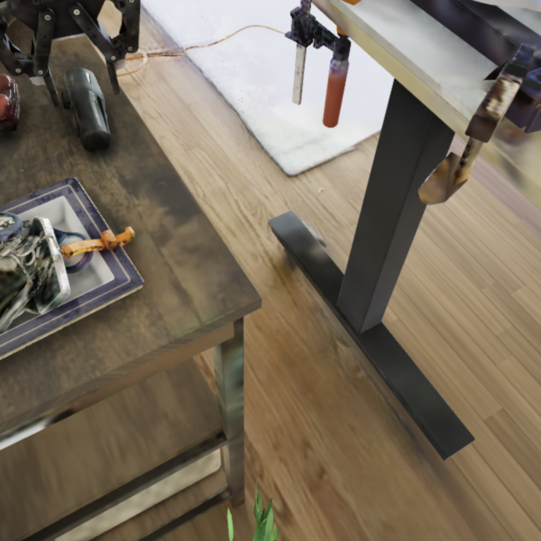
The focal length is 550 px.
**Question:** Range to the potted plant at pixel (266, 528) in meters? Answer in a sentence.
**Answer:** From the viewpoint of this photo, the potted plant at pixel (266, 528) is 0.622m away.

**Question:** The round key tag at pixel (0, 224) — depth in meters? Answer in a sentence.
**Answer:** The round key tag at pixel (0, 224) sits 0.426m from the camera.

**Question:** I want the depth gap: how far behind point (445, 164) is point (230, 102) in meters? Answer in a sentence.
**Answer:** Behind point (445, 164), at a greater camera distance, sits point (230, 102), by 1.171m.

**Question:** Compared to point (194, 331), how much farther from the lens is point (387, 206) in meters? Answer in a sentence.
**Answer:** Compared with point (194, 331), point (387, 206) is farther from the lens by 0.439m.

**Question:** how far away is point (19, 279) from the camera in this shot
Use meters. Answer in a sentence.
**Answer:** Looking through the camera, point (19, 279) is about 0.407m away.

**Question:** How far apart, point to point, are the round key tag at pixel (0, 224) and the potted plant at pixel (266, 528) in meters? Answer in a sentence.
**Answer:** In the real scene, the round key tag at pixel (0, 224) and the potted plant at pixel (266, 528) are separated by 0.430m, point to point.

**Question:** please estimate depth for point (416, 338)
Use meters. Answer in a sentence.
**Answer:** Relative to the camera, point (416, 338) sits at a depth of 1.304m.

